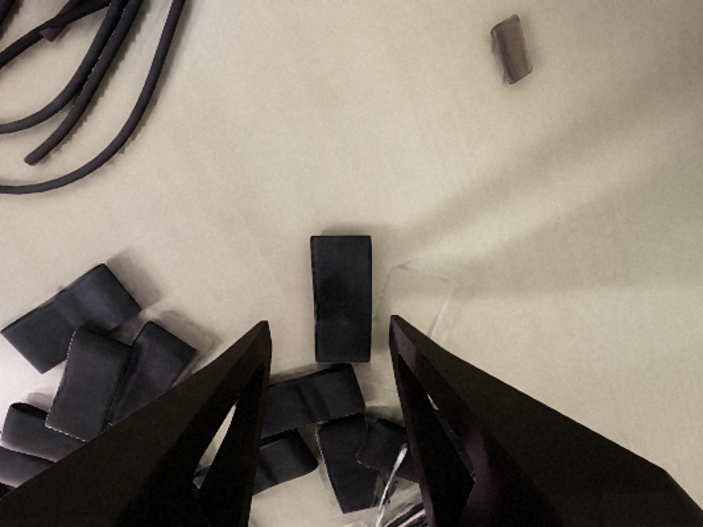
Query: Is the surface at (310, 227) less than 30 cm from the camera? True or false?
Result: True
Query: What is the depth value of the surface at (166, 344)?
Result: Roughly 11.8 cm
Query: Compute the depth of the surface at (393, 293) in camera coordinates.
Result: Roughly 12.8 cm
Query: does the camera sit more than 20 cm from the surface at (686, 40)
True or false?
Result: False
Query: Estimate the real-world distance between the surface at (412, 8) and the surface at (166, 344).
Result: Roughly 16.1 cm
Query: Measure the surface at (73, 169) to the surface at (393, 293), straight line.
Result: Roughly 13.9 cm
